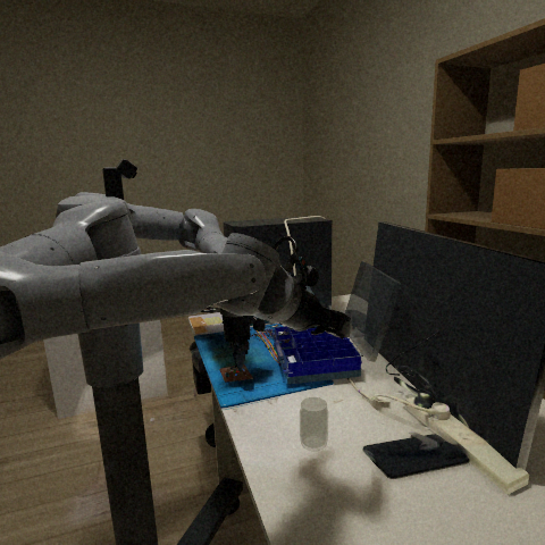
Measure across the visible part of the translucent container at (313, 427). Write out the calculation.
Real size: about 10.1 cm
Edges: (313, 397), (313, 451)
Size in the image = 451 - 397 = 54 px
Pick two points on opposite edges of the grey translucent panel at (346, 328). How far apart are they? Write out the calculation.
Real size: about 36.5 cm
Edges: (284, 376), (400, 288)
Size in the image = sqrt((400 - 284)^2 + (376 - 288)^2) = 146 px
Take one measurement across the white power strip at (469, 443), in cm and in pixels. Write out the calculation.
Real size: about 26.2 cm
Edges: (415, 396), (521, 487)
Size in the image = sqrt((521 - 415)^2 + (487 - 396)^2) = 140 px
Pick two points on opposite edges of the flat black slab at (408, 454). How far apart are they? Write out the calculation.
Real size: about 16.2 cm
Edges: (372, 462), (452, 445)
Size in the image = sqrt((452 - 372)^2 + (462 - 445)^2) = 82 px
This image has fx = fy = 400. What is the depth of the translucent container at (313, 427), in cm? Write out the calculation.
Distance = focal length * real size / size in the image = 400 * 10.1 / 54 = 74.8 cm
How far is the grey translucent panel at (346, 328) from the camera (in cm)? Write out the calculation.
Distance = focal length * real size / size in the image = 400 * 36.5 / 146 = 100.0 cm
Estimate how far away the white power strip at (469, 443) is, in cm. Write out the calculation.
Distance = focal length * real size / size in the image = 400 * 26.2 / 140 = 74.9 cm
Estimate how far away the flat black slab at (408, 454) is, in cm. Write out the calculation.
Distance = focal length * real size / size in the image = 400 * 16.2 / 82 = 79.0 cm
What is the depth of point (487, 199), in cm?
201.5
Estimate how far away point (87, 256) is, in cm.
61.9
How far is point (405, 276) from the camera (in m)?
1.07
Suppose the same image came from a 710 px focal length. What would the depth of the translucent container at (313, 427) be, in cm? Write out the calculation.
Distance = focal length * real size / size in the image = 710 * 10.1 / 54 = 132.8 cm
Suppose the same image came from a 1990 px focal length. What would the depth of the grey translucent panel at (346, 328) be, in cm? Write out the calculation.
Distance = focal length * real size / size in the image = 1990 * 36.5 / 146 = 497.5 cm
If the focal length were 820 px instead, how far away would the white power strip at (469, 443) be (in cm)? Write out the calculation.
Distance = focal length * real size / size in the image = 820 * 26.2 / 140 = 153.5 cm
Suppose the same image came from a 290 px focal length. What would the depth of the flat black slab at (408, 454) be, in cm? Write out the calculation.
Distance = focal length * real size / size in the image = 290 * 16.2 / 82 = 57.3 cm
